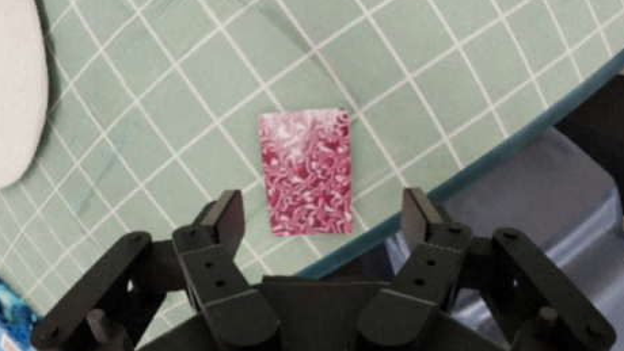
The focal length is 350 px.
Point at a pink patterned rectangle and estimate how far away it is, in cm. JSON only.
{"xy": [322, 184], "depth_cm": 22.8}
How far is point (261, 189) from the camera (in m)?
0.231
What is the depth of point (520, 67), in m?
0.202
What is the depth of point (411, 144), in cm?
22.0
